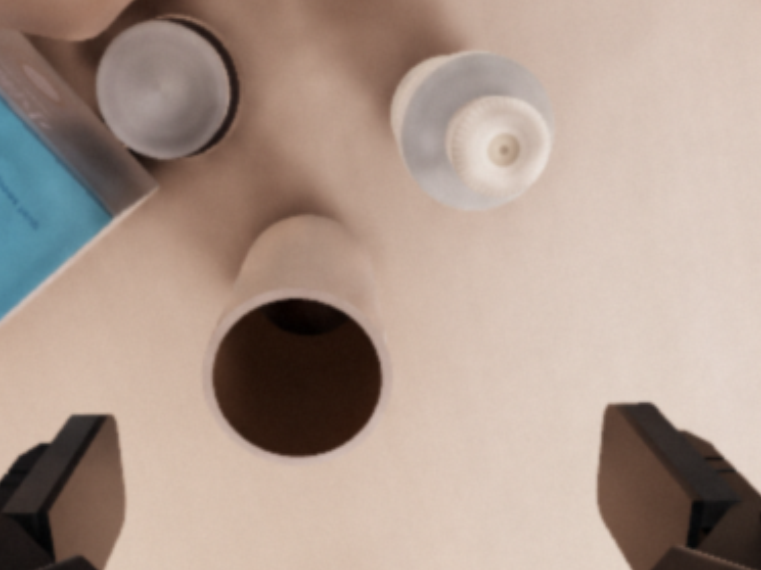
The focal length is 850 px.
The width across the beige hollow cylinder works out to 4.3 centimeters.
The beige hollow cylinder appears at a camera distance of 22.1 centimeters.
